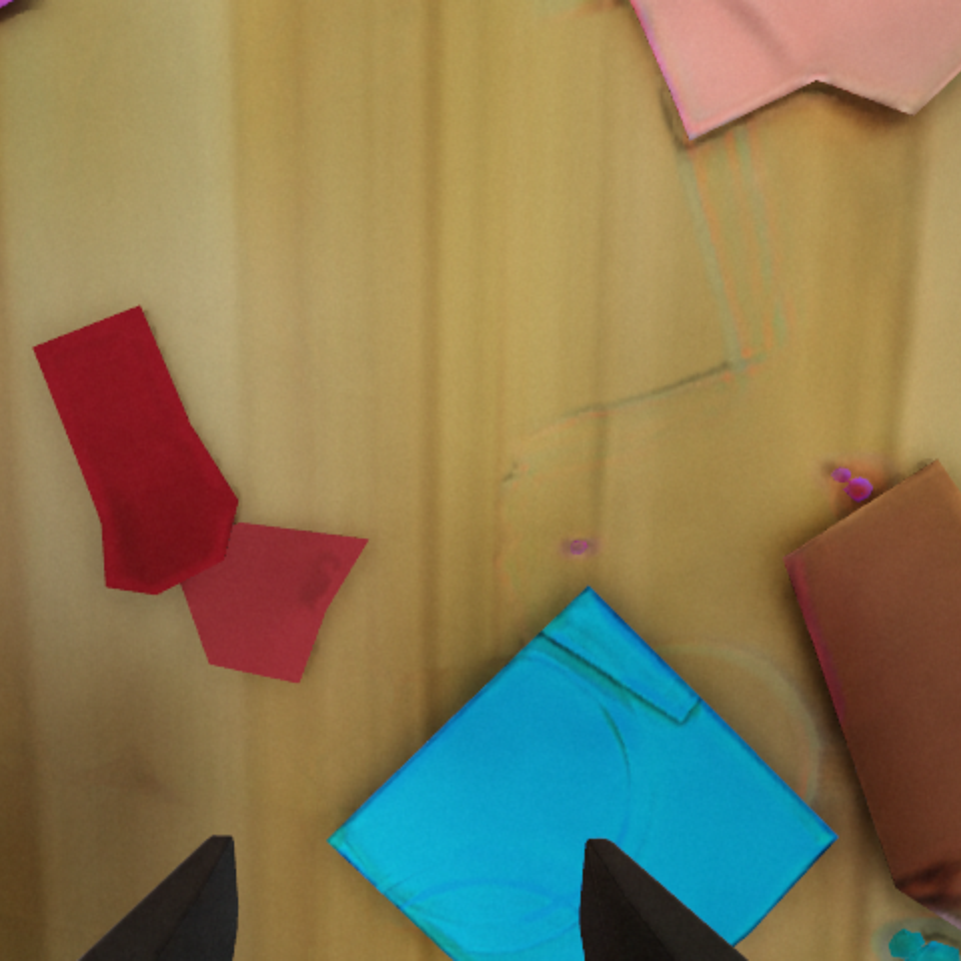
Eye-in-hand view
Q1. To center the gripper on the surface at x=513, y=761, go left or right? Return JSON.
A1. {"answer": "right"}

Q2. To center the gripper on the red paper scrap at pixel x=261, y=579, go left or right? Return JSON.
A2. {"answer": "left"}

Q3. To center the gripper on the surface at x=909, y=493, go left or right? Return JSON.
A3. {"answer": "right"}

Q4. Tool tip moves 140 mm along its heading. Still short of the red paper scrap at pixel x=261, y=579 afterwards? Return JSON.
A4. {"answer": false}

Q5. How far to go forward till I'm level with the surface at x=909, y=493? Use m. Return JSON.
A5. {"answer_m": 0.09}

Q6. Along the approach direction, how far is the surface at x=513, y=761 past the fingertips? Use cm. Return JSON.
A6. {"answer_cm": 8}

